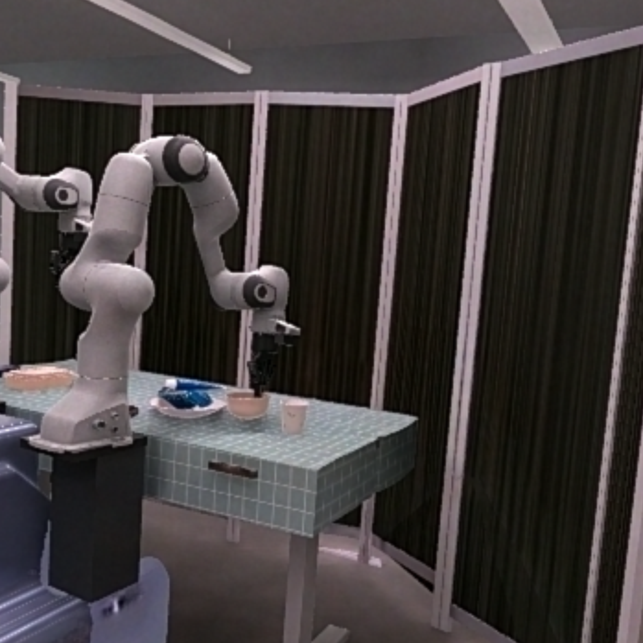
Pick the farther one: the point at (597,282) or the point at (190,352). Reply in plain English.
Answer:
Farther: the point at (190,352)
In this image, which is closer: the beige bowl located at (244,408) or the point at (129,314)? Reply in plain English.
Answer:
The point at (129,314) is the nearer one.
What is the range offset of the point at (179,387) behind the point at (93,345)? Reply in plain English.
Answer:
2.4 ft farther.
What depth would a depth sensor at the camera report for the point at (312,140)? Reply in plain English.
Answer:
I'd say 9.2 ft.
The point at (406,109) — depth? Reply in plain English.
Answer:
It's about 8.8 ft away.
